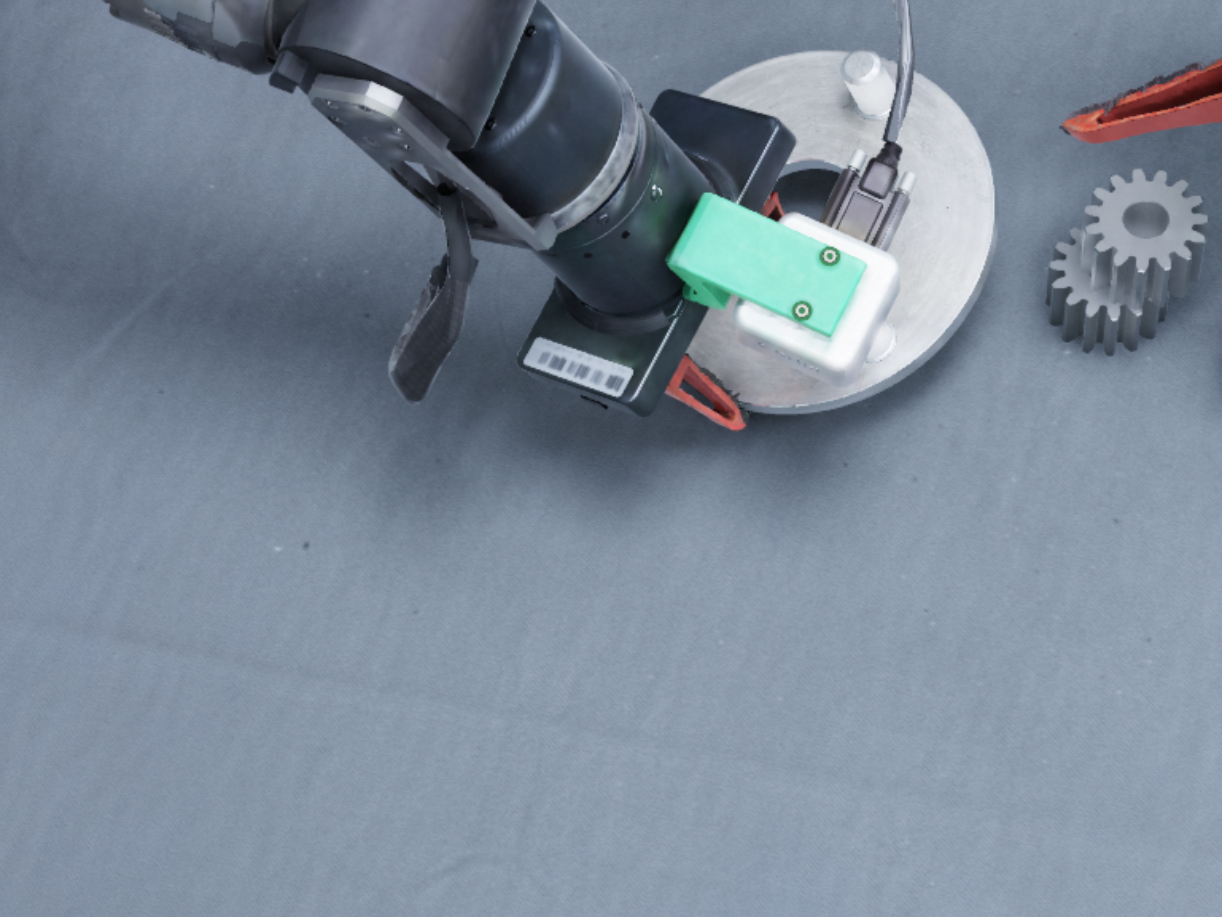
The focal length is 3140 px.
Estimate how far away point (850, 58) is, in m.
1.092
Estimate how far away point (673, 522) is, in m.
1.097
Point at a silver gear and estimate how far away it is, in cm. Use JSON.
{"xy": [1130, 250], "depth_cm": 106.8}
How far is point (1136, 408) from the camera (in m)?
1.096
